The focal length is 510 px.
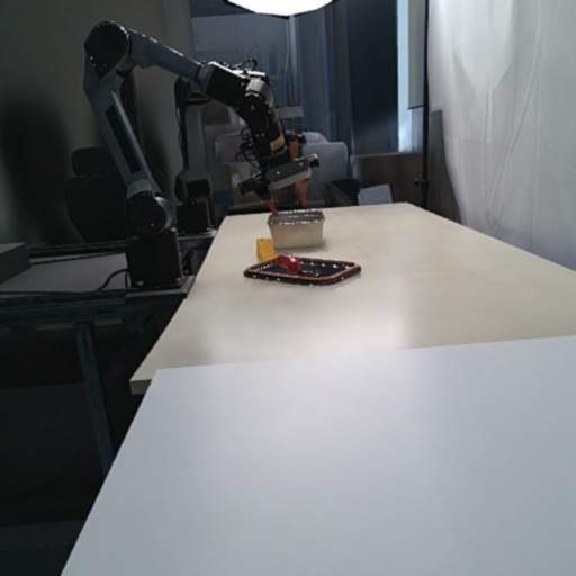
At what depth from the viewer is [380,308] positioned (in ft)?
2.581

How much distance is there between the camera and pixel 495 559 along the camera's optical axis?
0.307 metres

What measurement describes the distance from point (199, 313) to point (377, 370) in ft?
1.189

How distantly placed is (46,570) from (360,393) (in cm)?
104.6

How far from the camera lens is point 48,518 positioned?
1117 millimetres

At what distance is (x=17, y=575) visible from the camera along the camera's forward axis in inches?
45.58

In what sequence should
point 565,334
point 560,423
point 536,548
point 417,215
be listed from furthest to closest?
point 417,215, point 565,334, point 560,423, point 536,548

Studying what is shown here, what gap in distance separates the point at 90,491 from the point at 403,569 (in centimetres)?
108.6

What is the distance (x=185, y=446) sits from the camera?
44.9 centimetres

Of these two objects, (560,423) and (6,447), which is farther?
(6,447)

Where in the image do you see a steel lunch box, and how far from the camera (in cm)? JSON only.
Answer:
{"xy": [297, 232], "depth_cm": 127.2}

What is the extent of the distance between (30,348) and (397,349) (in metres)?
1.095

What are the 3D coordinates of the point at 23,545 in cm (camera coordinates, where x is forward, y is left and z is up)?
(111.2, 58.3, -56.6)

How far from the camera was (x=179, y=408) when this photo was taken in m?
0.514

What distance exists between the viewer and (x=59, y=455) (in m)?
1.168

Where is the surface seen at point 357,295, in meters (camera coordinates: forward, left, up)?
(0.863, -0.118, -0.012)

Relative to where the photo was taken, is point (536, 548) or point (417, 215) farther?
point (417, 215)

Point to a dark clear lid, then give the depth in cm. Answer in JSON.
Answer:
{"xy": [321, 269], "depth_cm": 103.7}

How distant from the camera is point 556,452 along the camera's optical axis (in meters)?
0.403
